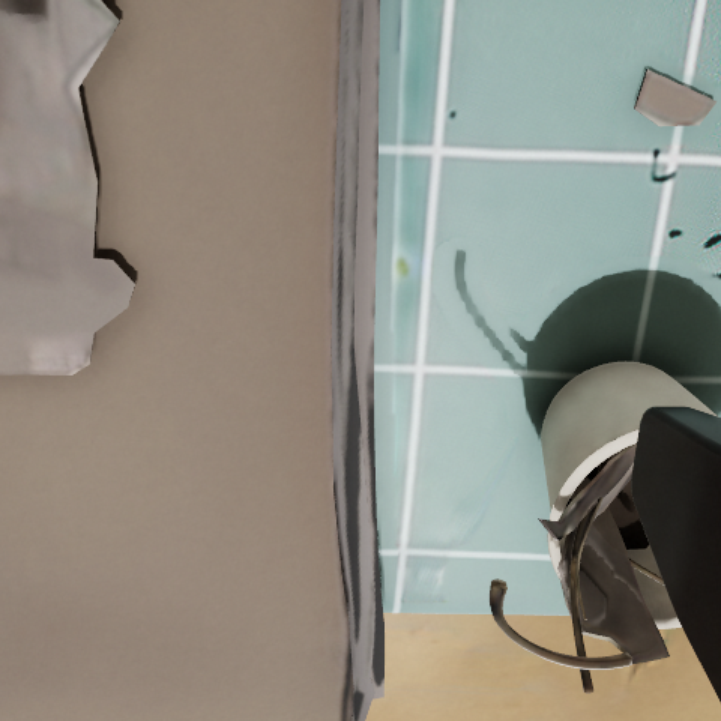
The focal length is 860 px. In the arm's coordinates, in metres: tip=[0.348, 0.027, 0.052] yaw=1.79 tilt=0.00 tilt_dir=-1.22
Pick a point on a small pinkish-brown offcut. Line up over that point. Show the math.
Small pinkish-brown offcut: at (664, 105)
Going straight down, the gripper lands at: (264, 235)
Error right in the image ≈ 0.092 m
Error up in the image ≈ 0.025 m
Image right, in the arm's axes = (cos(yaw), sin(yaw)) = (cos(1.79), sin(1.79)) = (-0.217, 0.976)
Image up, in the arm's axes = (-sin(yaw), cos(yaw)) = (-0.976, -0.217)
Move = error right × image right + error up × image up = 0.092 × (-0.217, 0.976) + 0.025 × (-0.976, -0.217) = (-0.044, 0.084) m
Target = tip + move = (0.348, 0.027) + (-0.044, 0.084) = (0.304, 0.111) m
Length of the move = √((-0.044)² + 0.084²) = 0.095 m
Already lined up (within 0.02 m)? 0.095 ≥ 0.02, so no
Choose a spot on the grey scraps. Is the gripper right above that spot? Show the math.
Grey scraps: at (594, 591)
Going straight down, the gripper lands at: (264, 235)
Error right in the image ≈ 0.074 m
Error up in the image ≈ -0.077 m
Image right, in the arm's axes = (cos(yaw), sin(yaw)) = (cos(1.79), sin(1.79)) = (-0.217, 0.976)
Image up, in the arm's axes = (-sin(yaw), cos(yaw)) = (-0.976, -0.217)
Move = error right × image right + error up × image up = 0.074 × (-0.217, 0.976) + (-0.077) × (-0.976, -0.217) = (0.059, 0.089) m
Target = tip + move = (0.348, 0.027) + (0.059, 0.089) = (0.407, 0.116) m
Length of the move = √(0.059² + 0.089²) = 0.107 m
Lined up (within 0.02 m)? 0.107 ≥ 0.02, so no
